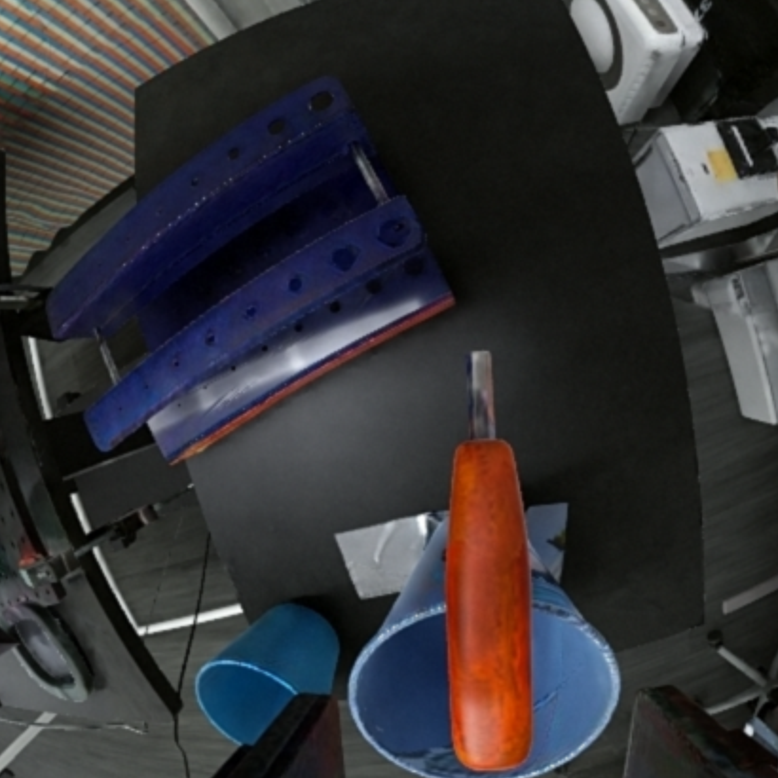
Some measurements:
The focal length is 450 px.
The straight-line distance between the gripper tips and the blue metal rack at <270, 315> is 16.1 cm.
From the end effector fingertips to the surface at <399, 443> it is 20.3 cm.
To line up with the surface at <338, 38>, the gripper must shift left.
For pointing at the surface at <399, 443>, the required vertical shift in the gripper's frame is up.
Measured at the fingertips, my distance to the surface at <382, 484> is 20.6 cm.
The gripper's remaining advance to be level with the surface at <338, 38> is 10.9 cm.
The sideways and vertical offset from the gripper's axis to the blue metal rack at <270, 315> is 7.8 cm left and 10.6 cm up.
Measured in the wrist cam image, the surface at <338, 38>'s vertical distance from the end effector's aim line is 32.1 cm up.
